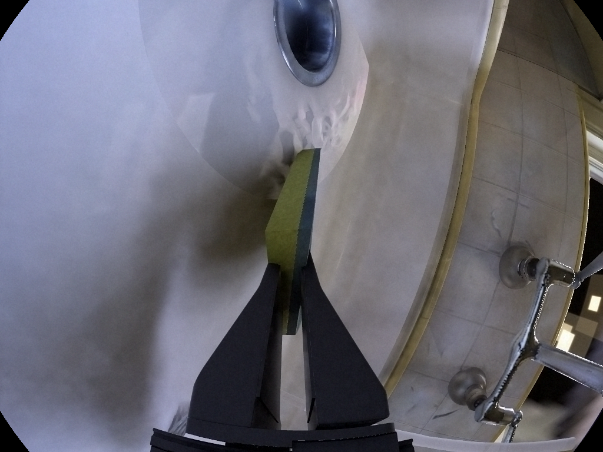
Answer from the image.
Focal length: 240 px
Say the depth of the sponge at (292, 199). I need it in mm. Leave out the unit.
113
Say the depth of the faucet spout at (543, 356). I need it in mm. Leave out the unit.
157
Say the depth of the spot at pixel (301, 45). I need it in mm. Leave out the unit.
191
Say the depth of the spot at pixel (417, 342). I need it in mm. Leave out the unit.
313
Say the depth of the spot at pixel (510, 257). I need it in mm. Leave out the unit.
264
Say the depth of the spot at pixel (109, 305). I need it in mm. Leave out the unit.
77
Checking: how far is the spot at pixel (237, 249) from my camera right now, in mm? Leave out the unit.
152
